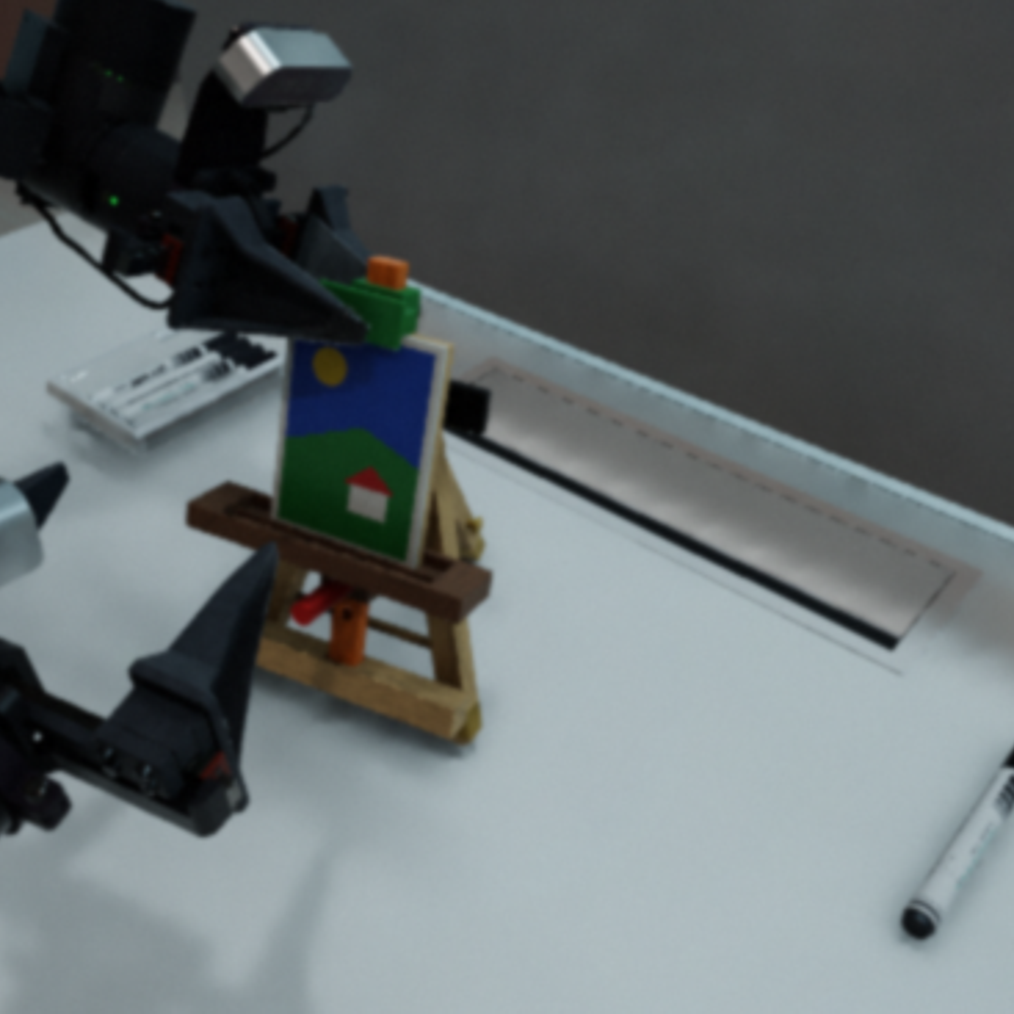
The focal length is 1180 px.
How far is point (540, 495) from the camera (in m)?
0.790
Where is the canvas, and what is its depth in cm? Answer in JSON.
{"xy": [327, 471], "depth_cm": 55.7}
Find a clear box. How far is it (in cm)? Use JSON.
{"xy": [161, 432], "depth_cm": 81.6}
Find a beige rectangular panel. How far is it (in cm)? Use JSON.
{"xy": [855, 559], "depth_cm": 73.8}
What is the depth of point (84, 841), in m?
0.565
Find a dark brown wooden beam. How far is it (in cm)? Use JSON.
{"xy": [451, 584], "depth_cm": 53.3}
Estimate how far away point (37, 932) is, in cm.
52.6
